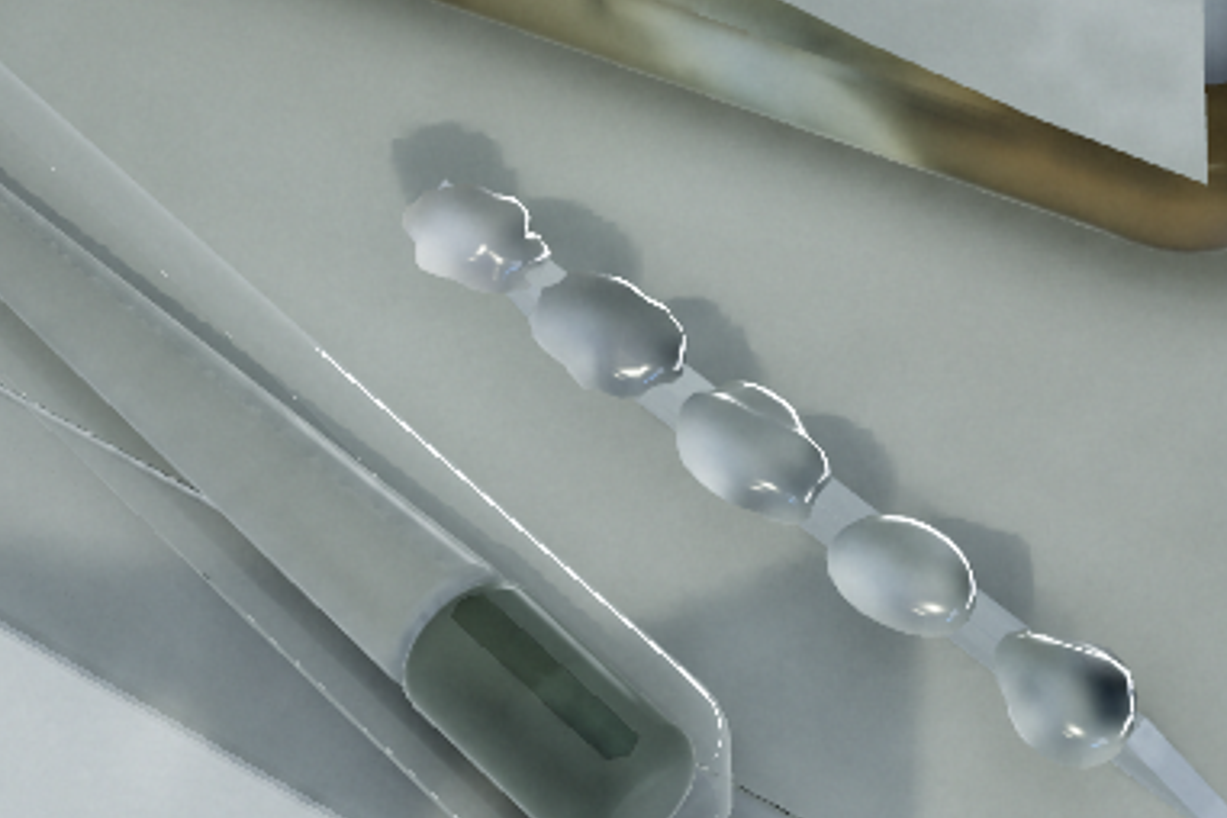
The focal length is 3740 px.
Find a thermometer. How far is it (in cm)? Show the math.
Position in the image: (291, 504)
Edges: (103, 482), (273, 306)
Size in pixels = √((273 − 103)² + (482 − 306)²) = 245 px
True size ≈ 2.0 cm
Distance from the camera = focal length × true size ÷ size in pixels = 3740 × 2.0 ÷ 245 = 30.5 cm
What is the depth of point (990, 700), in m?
0.289
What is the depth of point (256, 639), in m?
0.292
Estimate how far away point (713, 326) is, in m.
0.314
